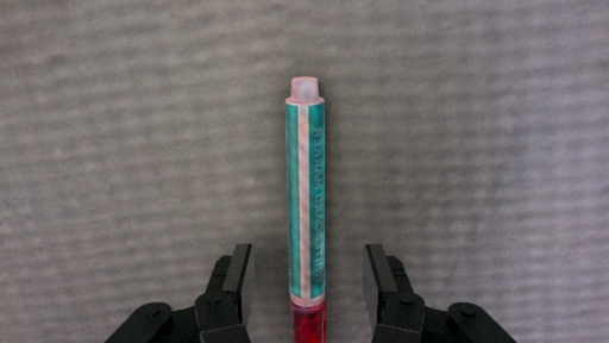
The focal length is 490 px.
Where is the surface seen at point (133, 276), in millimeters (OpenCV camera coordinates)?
(-82, 51, 234)

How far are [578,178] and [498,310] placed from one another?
0.074m

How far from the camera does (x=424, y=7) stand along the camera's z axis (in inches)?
7.49

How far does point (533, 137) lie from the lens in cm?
20.8

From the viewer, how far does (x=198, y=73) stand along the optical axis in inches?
7.86

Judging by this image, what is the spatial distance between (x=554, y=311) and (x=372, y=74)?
0.491ft

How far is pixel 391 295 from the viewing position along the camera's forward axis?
160mm

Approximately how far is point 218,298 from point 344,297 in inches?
3.76

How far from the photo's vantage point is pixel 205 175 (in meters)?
0.215

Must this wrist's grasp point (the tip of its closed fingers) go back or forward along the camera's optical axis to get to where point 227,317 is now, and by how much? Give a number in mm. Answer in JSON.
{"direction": "back", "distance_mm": 49}

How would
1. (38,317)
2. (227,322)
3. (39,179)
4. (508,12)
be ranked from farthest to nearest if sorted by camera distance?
(38,317) > (39,179) > (508,12) > (227,322)

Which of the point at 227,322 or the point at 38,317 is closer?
the point at 227,322

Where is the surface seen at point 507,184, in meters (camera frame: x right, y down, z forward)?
(0.090, 0.006, 0.216)

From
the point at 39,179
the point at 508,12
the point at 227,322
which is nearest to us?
the point at 227,322

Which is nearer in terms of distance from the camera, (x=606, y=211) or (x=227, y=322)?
(x=227, y=322)

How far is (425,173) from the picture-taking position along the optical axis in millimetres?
214

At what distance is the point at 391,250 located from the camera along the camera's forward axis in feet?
0.748

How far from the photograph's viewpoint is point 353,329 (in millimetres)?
244

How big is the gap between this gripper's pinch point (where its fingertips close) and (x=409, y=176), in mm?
61

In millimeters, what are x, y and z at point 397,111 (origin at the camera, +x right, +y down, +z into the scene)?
(39, -25, 205)

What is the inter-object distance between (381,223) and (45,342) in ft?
0.591

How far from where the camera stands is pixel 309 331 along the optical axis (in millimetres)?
224

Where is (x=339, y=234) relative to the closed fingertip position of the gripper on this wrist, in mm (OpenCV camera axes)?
(14, -11, 26)

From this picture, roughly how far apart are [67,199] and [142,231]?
0.036 meters

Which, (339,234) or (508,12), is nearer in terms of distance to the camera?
(508,12)

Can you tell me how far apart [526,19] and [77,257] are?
0.222m

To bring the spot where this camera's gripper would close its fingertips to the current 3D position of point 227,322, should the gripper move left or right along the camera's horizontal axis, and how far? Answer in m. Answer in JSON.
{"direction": "left", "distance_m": 0.025}
